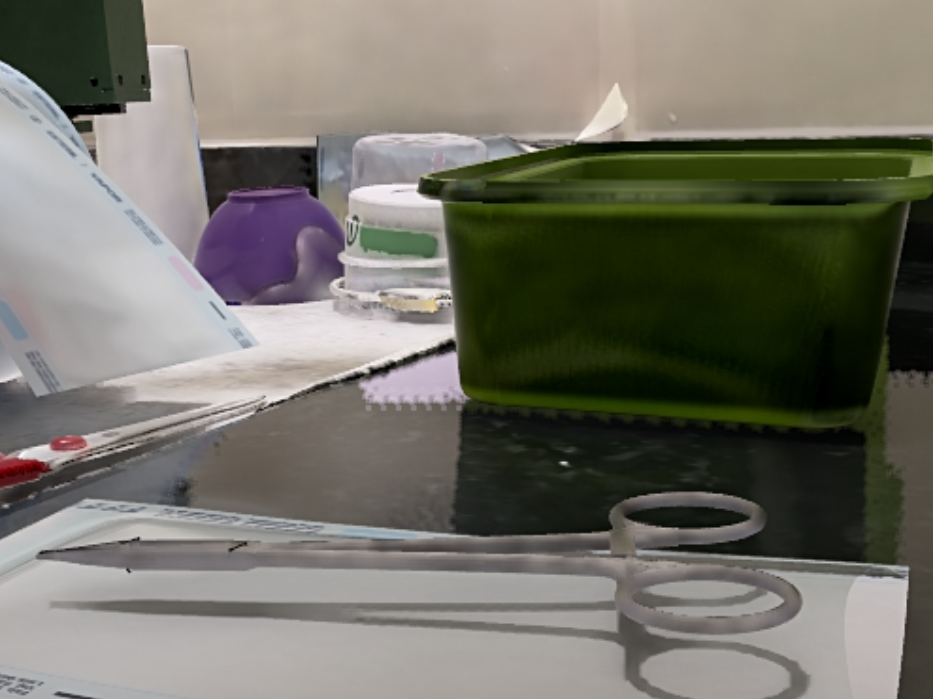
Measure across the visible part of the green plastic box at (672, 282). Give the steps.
True size ≈ 12.9 cm
Endpoints: (448, 282), (895, 282)
Apparent size = 895 − 448 = 447 px
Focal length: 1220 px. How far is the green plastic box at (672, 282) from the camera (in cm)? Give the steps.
Depth = focal length × true size / apparent size = 1220 × 12.9 / 447 = 35.2 cm
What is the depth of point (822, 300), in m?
0.338
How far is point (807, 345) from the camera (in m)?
0.344
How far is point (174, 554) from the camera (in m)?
0.237
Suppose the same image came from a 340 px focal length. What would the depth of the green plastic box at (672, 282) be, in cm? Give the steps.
Depth = focal length × true size / apparent size = 340 × 12.9 / 447 = 9.8 cm
